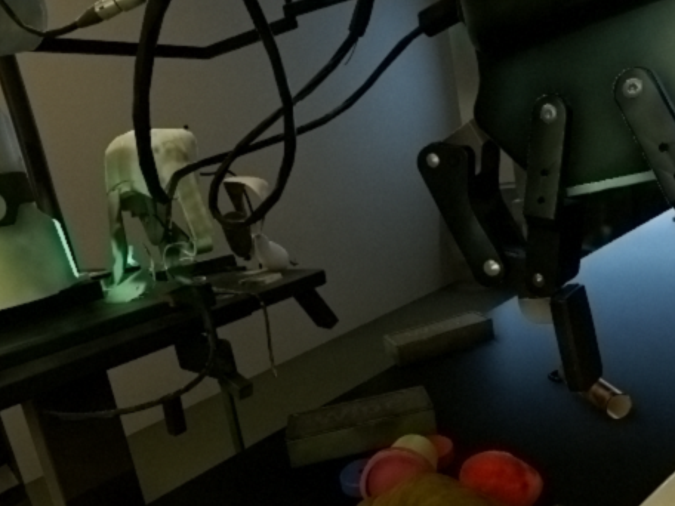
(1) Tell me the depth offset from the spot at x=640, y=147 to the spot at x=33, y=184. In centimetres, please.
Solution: 85.5
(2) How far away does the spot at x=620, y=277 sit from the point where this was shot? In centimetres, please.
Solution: 79.8
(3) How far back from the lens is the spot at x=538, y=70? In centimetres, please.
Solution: 17.6
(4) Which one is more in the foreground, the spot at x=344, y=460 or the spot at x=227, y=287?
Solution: spot at x=344, y=460
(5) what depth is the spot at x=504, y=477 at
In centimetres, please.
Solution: 32.2
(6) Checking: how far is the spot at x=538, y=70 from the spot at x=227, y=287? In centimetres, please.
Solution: 64.6
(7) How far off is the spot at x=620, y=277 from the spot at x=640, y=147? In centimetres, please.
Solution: 73.2
